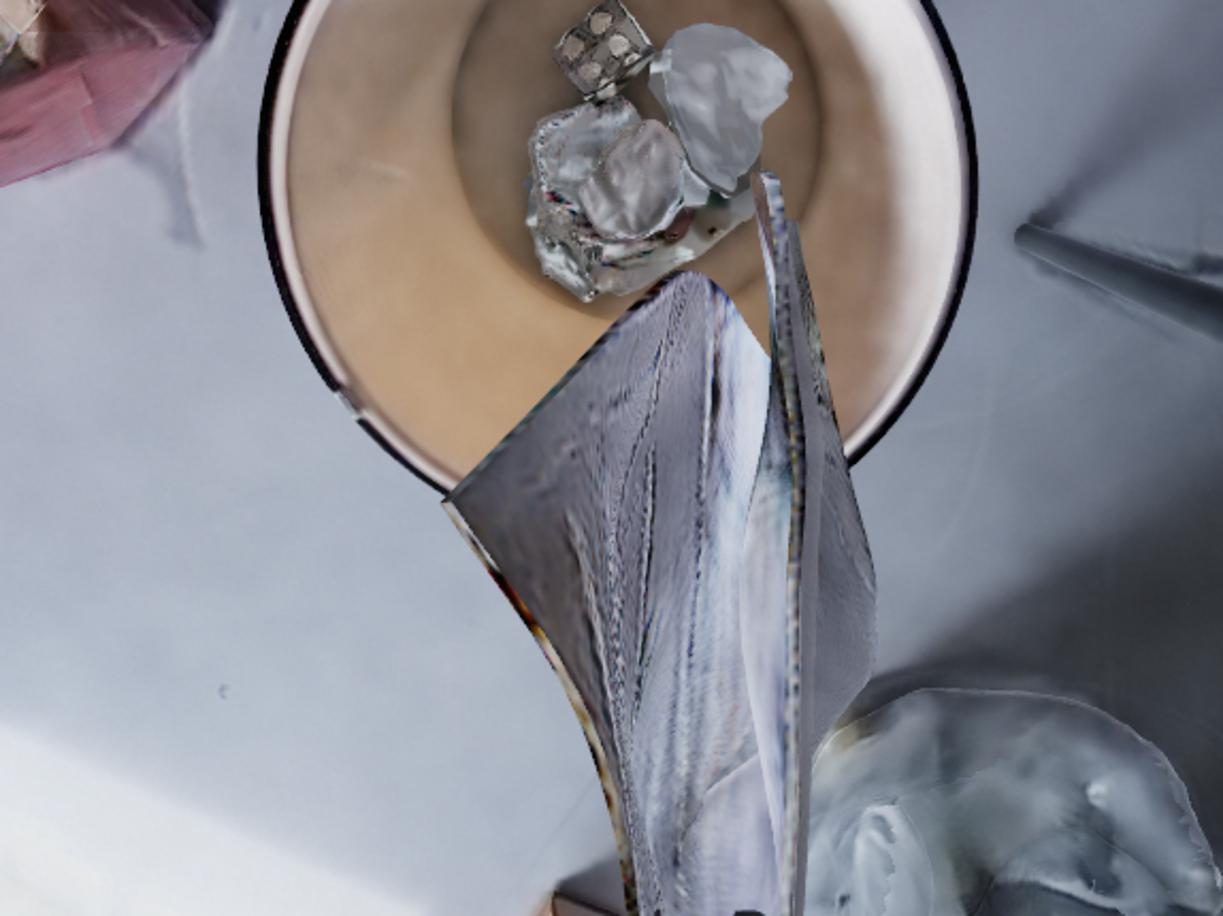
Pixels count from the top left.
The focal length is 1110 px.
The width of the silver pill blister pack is 4.2 centimeters.
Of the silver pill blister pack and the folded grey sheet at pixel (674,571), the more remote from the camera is the silver pill blister pack.
